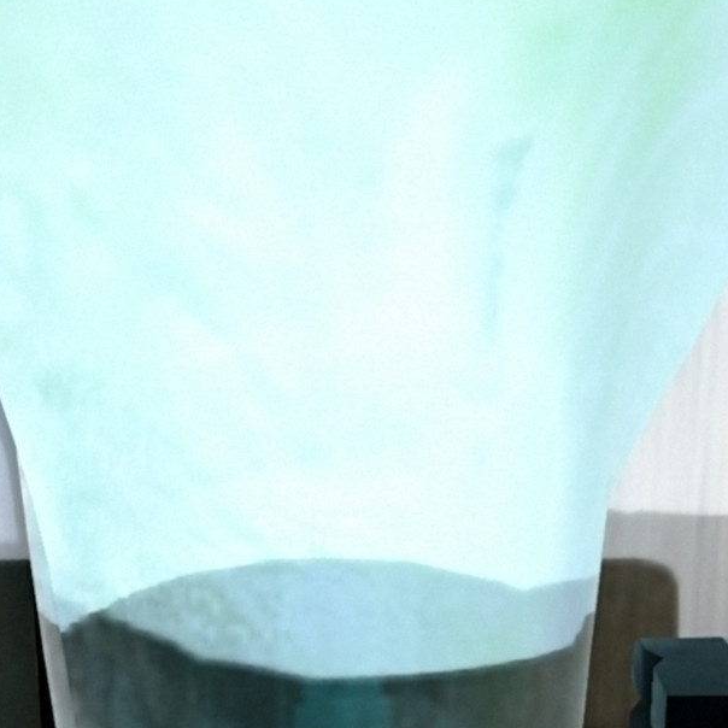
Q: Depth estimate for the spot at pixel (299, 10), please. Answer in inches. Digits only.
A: 5.2
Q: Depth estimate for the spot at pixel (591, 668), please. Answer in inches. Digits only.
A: 10.3
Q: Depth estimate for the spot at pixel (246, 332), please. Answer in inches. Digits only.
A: 5.7
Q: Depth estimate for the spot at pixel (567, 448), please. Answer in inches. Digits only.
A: 6.5
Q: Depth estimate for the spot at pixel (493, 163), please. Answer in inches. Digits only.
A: 5.6
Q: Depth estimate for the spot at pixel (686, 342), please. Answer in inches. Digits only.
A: 7.5
